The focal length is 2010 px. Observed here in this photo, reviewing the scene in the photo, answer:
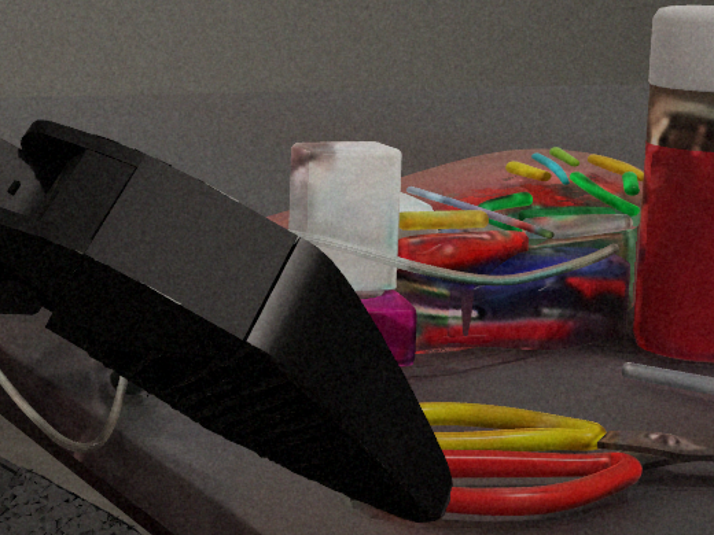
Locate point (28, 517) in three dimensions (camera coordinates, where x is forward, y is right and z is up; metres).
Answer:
(0.416, -0.069, -0.052)

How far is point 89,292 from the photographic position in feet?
1.097

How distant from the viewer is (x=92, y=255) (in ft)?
1.077

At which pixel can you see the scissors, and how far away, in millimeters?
[573, 432], 756 millimeters

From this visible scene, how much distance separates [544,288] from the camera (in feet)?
3.084

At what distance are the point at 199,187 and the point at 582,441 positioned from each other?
43.1 centimetres

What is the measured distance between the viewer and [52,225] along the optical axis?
1.086 ft

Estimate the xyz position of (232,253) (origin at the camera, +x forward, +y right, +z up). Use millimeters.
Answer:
(340, -21, 2)

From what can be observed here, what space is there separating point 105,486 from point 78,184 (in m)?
0.526

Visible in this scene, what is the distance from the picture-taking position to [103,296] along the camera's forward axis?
33.4 centimetres

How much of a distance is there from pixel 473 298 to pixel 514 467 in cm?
23.4

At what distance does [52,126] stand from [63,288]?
30 mm

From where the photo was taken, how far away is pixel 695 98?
2.976 ft

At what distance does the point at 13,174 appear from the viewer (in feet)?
1.131

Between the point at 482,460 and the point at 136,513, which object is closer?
the point at 482,460

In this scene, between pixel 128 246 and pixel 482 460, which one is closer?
pixel 128 246

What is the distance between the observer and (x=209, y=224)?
13.43 inches

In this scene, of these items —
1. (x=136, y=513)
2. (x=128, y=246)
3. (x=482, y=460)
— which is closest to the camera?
(x=128, y=246)
